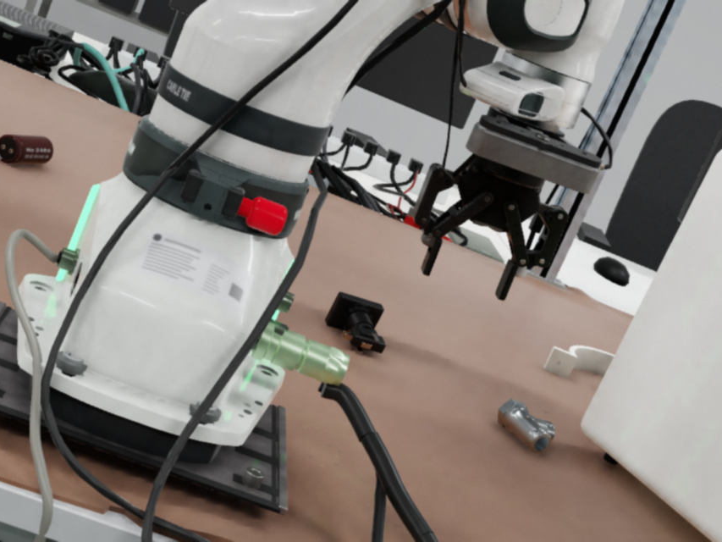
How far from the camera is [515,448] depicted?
108.2 cm

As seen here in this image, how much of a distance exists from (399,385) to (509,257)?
1026 millimetres

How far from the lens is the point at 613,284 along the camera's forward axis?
2294 mm

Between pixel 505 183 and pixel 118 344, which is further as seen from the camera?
pixel 505 183

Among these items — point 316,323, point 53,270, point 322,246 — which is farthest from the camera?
point 322,246

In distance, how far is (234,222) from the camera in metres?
0.78

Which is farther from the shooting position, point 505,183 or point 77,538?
point 505,183

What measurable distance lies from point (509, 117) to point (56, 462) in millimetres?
614

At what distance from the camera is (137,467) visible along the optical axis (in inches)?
29.61

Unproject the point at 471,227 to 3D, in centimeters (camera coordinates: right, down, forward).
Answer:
(19.4, -7.7, 223.9)

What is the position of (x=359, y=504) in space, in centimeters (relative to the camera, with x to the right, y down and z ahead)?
(-0.1, 15.3, 83.4)

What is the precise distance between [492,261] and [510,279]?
63.5cm

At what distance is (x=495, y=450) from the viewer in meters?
1.05

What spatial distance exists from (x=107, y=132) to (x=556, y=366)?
25.60 inches

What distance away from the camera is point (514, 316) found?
1.58 metres

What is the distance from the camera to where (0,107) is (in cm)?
150.8

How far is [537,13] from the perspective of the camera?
3.582 ft
